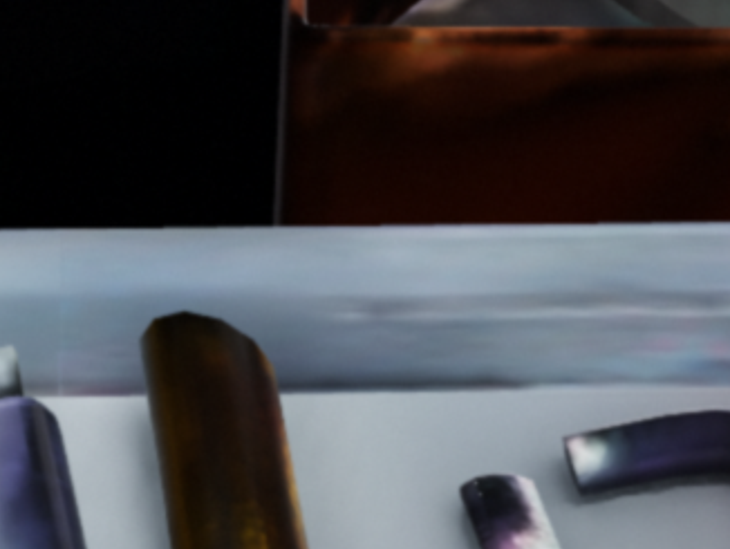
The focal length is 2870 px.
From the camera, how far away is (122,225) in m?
1.054

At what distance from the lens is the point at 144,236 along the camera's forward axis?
1.413ft

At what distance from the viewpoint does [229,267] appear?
423mm

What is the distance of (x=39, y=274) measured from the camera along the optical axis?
419 mm

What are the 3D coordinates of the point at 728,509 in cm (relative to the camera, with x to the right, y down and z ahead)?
(5.0, 3.2, 39.5)

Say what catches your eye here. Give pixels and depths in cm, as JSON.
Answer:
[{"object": "dark brown screwdriver", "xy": [222, 415], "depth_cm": 37.6}]

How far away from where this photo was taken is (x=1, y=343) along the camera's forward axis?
1.341 ft

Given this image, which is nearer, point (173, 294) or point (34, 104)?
point (173, 294)

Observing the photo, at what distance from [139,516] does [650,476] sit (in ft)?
0.230

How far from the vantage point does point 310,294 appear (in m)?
0.419

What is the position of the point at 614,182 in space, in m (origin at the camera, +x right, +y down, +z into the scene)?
(0.068, -0.025, 0.779)

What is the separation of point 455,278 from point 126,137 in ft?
1.979

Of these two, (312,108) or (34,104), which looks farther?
(34,104)

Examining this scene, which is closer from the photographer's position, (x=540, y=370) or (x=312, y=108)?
(x=540, y=370)

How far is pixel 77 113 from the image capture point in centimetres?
99.7

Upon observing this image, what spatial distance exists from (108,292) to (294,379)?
3.2cm

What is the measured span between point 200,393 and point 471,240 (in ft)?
0.227

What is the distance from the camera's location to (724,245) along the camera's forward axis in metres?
0.433
